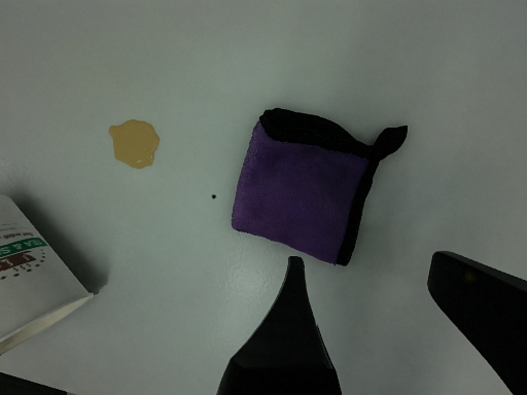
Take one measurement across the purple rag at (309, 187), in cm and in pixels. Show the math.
Real span ≈ 11.2 cm
Opposite edges: (289, 245), (333, 122)
Apparent span = √((333 - 289)² + (245 - 122)²) = 131 px
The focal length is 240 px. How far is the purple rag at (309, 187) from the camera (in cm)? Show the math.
Depth = focal length × real span / apparent span = 240 × 11.2 / 131 = 20.5 cm
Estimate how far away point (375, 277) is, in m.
0.22
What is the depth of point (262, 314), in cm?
22.9
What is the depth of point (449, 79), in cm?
20.3
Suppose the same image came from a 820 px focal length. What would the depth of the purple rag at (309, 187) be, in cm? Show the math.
Depth = focal length × real span / apparent span = 820 × 11.2 / 131 = 70.1 cm
